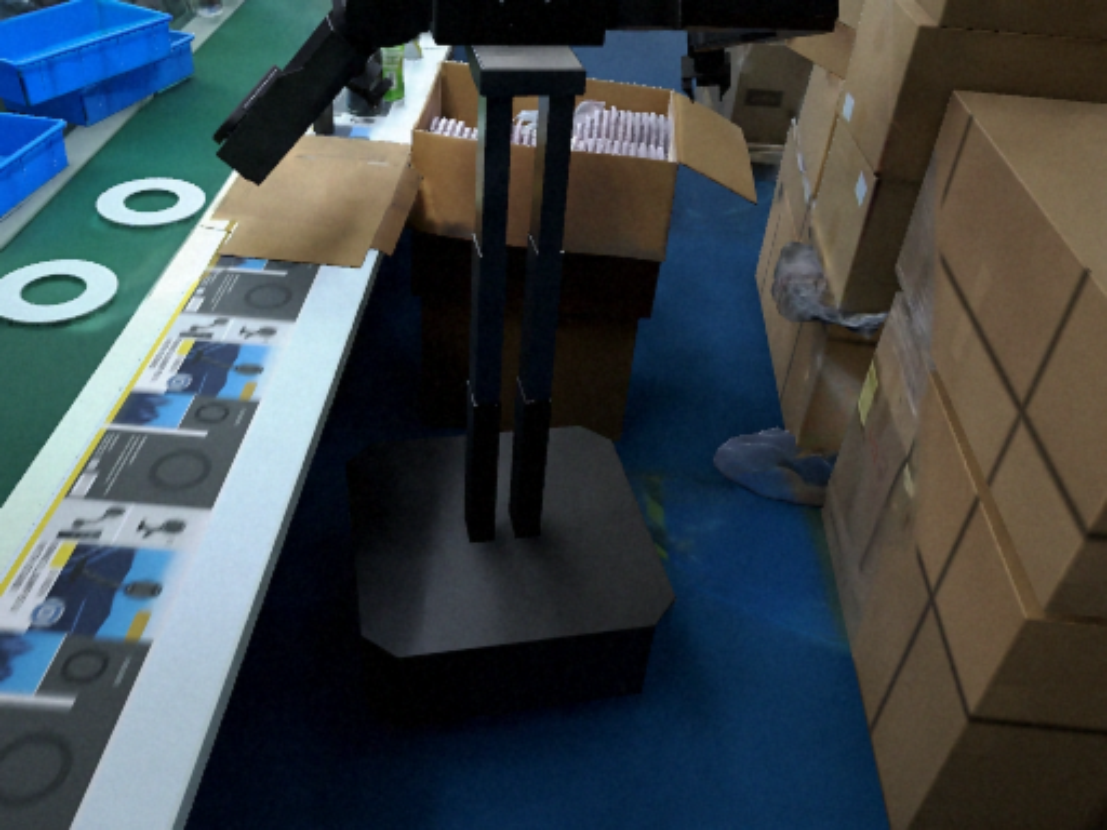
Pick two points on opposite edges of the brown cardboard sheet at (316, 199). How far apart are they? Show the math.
Actual size: about 36.6 cm
Edge pixels: (223, 192), (410, 207)
Size in pixels = sqrt((410 - 223)^2 + (207 - 192)^2) = 188 px
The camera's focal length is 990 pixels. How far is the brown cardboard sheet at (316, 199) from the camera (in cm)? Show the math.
Distance from the camera = focal length * actual size / size in pixels = 990 * 36.6 / 188 = 192.7 cm
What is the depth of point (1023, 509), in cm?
148.2
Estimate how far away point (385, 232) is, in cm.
188.5
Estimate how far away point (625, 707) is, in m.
2.02
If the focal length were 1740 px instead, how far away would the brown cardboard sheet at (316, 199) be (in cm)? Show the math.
Distance from the camera = focal length * actual size / size in pixels = 1740 * 36.6 / 188 = 338.7 cm
